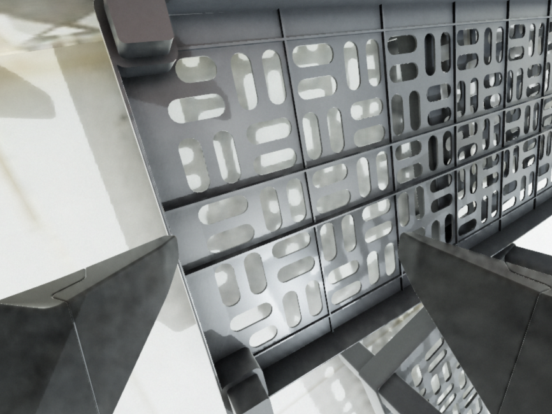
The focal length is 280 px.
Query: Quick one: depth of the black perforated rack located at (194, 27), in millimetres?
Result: Looks like 134 millimetres.
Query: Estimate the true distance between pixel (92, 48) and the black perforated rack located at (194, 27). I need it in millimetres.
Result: Estimated: 63 millimetres.
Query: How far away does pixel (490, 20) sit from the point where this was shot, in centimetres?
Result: Maybe 22.8 centimetres.
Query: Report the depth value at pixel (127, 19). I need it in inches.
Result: It's about 3.6 inches away.
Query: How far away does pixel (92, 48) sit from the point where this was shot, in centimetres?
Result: 15.0 centimetres from the camera.
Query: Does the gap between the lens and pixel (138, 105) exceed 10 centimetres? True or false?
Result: True
